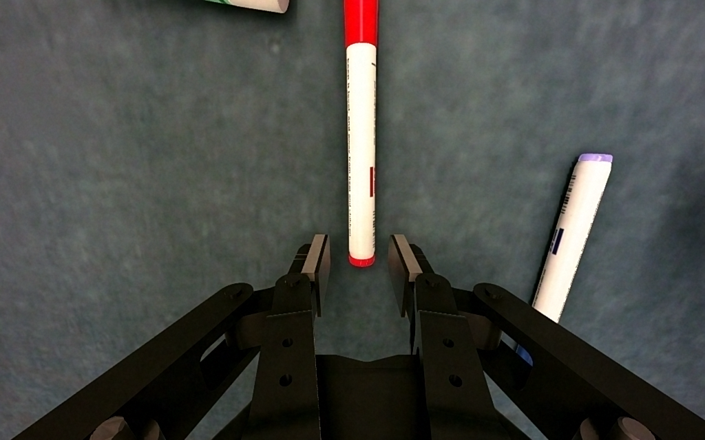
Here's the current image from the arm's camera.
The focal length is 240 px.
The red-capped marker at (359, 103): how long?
112 millimeters
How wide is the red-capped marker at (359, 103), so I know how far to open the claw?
14 millimeters
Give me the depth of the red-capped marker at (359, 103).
118 millimeters
